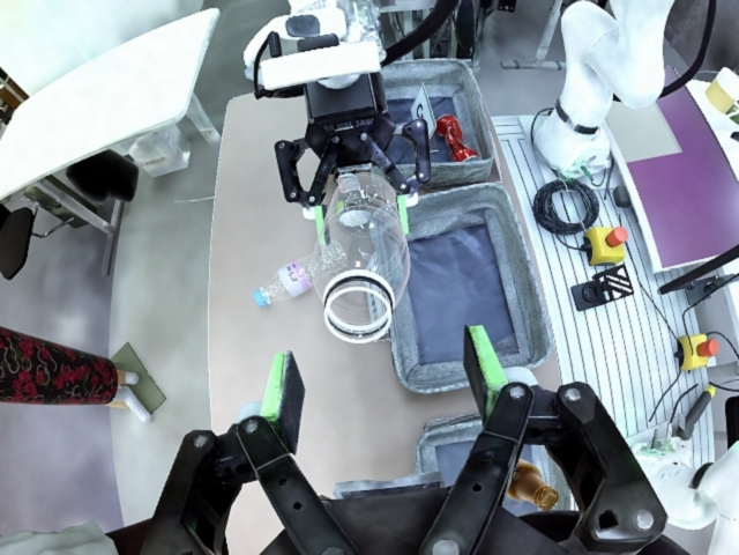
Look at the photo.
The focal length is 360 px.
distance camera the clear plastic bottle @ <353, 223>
9.7 inches
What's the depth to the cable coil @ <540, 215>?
29.5 inches
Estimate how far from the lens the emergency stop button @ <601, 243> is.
26.9 inches
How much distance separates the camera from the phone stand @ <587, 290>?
27.8 inches
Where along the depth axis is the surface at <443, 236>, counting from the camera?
24.6 inches
